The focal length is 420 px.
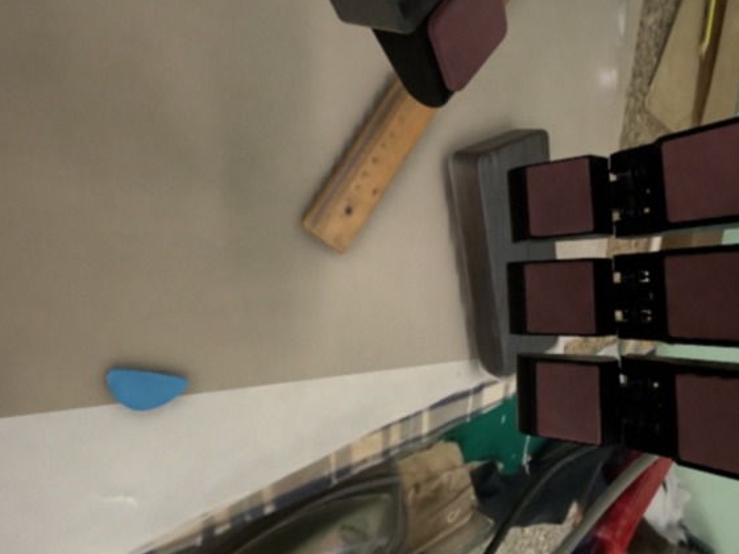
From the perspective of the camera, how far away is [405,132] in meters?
0.267

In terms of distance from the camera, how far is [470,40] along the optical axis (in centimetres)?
9.7

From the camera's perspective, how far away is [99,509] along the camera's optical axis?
23.9 centimetres

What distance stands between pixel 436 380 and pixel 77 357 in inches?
9.93

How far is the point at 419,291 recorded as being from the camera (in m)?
0.320

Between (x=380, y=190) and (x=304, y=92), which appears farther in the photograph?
(x=380, y=190)

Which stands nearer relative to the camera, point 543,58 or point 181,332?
point 181,332

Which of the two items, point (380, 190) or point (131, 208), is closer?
point (131, 208)

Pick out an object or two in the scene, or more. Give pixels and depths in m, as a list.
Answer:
- white sheet (24, 504): 0.219 m
- long wooden ruler (366, 154): 0.258 m

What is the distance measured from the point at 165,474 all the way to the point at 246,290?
121mm

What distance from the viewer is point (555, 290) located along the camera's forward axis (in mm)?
142

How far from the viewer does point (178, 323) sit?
9.25 inches

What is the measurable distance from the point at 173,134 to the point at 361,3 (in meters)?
0.158

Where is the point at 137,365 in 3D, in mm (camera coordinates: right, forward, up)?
(-126, 229, -48)

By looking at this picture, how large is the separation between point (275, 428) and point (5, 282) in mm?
171

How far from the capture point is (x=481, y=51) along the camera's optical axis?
0.333ft

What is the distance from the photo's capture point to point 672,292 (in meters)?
0.124

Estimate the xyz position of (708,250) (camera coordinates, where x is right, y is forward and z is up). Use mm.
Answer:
(95, 120, 7)
